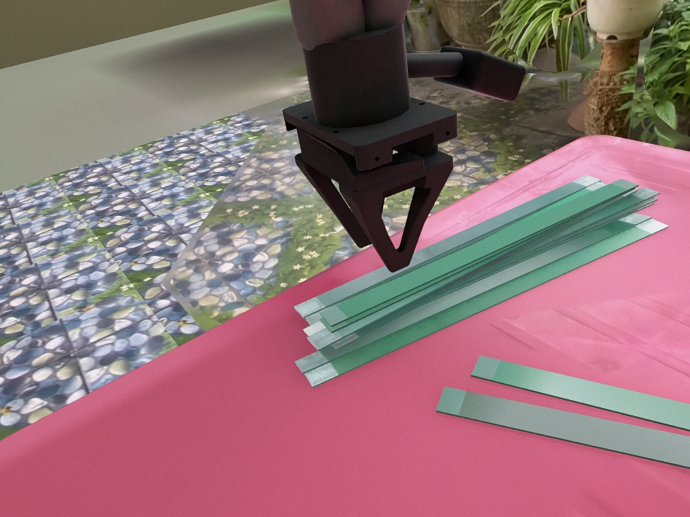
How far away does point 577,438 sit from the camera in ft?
0.941

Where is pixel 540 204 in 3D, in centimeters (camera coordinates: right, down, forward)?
(17.2, -4.8, 49.1)

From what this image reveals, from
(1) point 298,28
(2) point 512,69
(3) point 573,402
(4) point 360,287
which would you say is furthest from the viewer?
(4) point 360,287

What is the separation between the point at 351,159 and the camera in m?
0.306

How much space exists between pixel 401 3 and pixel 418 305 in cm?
19.6

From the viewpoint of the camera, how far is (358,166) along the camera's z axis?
28.7 centimetres

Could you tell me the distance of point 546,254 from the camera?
430 mm

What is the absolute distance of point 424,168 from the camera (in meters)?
0.314

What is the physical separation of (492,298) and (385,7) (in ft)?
0.685

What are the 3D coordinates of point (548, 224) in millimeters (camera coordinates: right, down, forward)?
(162, -27, 443)

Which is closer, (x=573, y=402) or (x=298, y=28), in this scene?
(x=298, y=28)

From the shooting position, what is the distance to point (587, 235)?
17.52 inches

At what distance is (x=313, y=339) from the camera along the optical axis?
37.3 cm

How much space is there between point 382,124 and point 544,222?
205 millimetres

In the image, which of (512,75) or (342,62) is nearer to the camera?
(342,62)

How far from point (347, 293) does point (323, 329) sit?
0.157 ft

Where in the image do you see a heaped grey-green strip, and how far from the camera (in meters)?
[545,235], 0.442 meters

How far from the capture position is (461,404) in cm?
31.8
